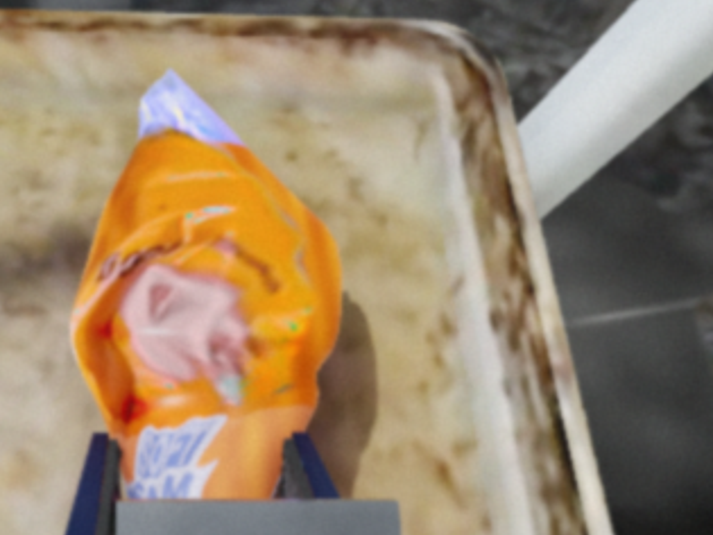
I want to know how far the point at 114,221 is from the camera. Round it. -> 8 in
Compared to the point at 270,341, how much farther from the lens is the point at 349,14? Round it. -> 27 in
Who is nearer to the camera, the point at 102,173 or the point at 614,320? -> the point at 102,173
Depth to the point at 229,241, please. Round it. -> 8 in
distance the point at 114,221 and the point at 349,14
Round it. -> 29 in
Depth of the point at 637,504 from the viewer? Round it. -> 28 in
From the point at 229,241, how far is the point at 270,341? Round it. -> 1 in
